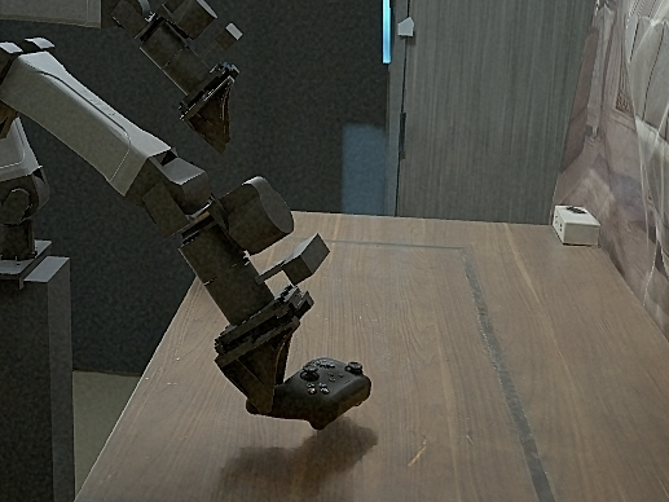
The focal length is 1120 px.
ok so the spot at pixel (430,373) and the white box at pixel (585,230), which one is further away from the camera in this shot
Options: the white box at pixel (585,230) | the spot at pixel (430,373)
the white box at pixel (585,230)
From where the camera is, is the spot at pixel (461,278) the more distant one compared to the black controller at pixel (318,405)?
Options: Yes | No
Yes
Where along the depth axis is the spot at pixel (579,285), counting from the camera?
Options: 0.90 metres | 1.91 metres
1.91 metres
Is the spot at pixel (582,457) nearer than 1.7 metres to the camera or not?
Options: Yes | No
Yes
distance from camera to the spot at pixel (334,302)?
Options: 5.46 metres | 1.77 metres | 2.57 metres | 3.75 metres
1.77 metres
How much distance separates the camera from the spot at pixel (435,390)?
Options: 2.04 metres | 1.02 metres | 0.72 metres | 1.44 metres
1.44 metres
